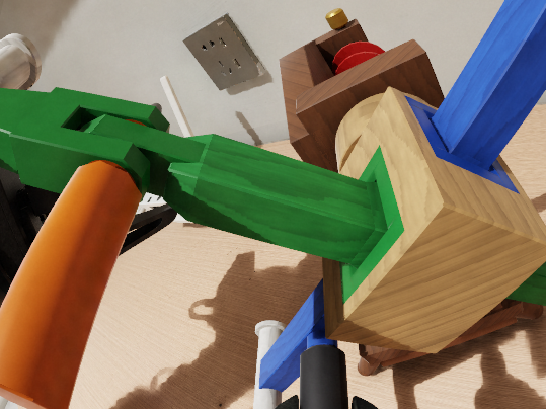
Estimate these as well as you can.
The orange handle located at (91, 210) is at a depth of 4cm.
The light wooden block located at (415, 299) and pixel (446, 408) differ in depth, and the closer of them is the light wooden block located at (415, 299).
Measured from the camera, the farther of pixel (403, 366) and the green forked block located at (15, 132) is pixel (403, 366).
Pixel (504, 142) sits 6cm from the camera.
